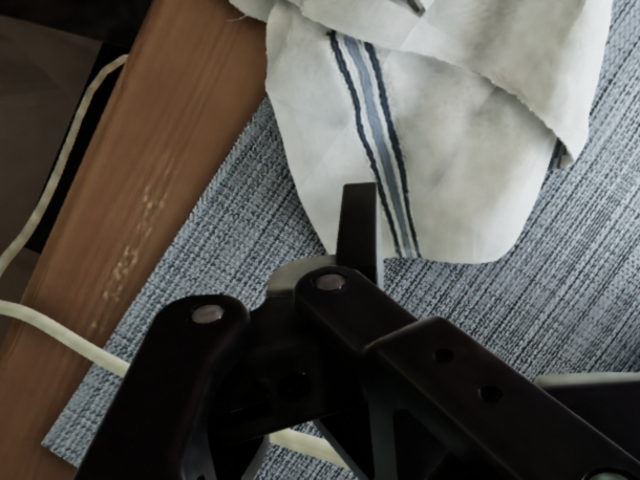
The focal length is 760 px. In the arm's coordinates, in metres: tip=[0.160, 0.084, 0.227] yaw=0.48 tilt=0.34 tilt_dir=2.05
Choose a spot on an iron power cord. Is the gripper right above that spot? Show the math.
Iron power cord: at (29, 227)
Where the gripper would land: (470, 158)
Offset right in the picture ≈ -0.251 m
Offset up in the picture ≈ -0.033 m
Picture right, in the arm's axes = (cos(yaw), sin(yaw)) = (cos(0.48), sin(0.48)) = (0.887, 0.462)
Picture up, in the arm's axes = (-sin(yaw), cos(yaw)) = (-0.462, 0.887)
Move = offset right × picture right + offset up × picture up = -0.251 × (0.887, 0.462) + (-0.033) × (-0.462, 0.887) = (-0.207, -0.145) m
Goal = tip + move = (0.160, 0.084) + (-0.207, -0.145) = (-0.047, -0.061) m
Distance to move = √((-0.207)² + (-0.145)²) = 0.253 m
Lined up (within 0.02 m)? 0.253 ≥ 0.02, so no
